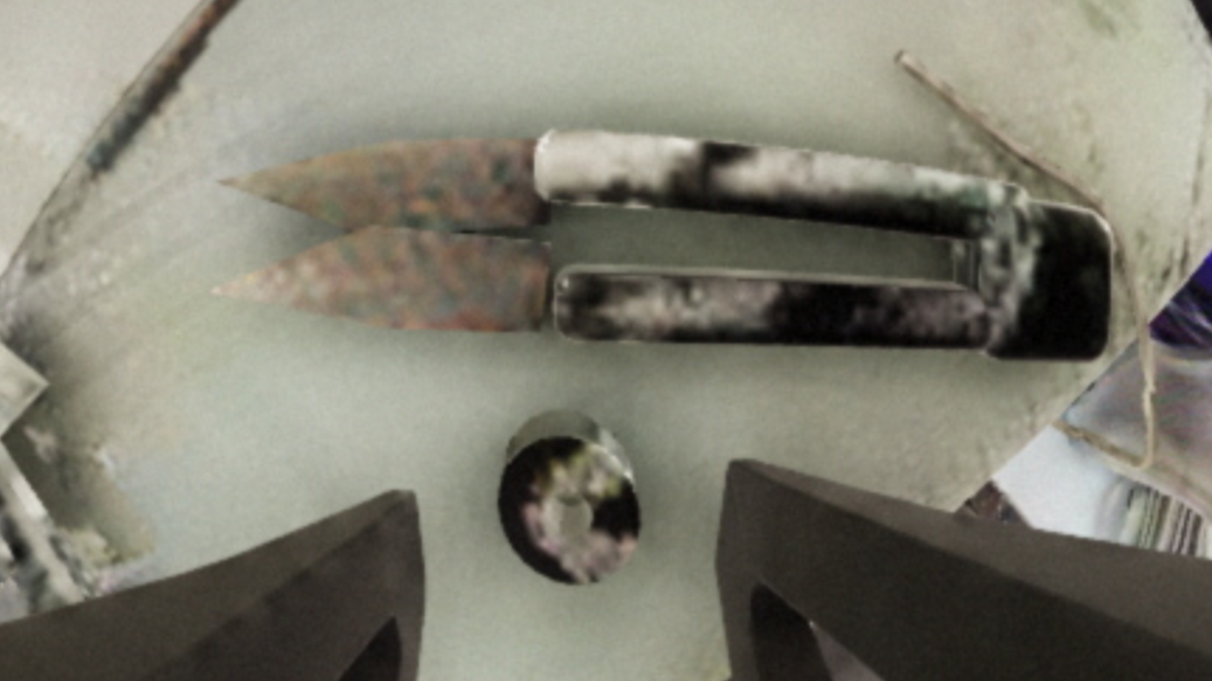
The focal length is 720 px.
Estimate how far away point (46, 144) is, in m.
0.073
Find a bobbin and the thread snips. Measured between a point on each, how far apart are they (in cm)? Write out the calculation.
Bobbin: at (549, 491), depth ~ 7.6 cm
Thread snips: at (409, 279), depth ~ 7.3 cm
Offset in the image plane ~ 2.7 cm
Depth offset = 7.6 - 7.3 = 0.3 cm
Distance = sqrt(offset in the image plane**2 + depth offset**2) = sqrt(2.7**2 + 0.3**2) = 2.7 cm
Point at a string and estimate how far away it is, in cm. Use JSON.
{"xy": [932, 85], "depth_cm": 7.0}
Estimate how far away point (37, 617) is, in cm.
2.8
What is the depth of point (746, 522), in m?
0.066
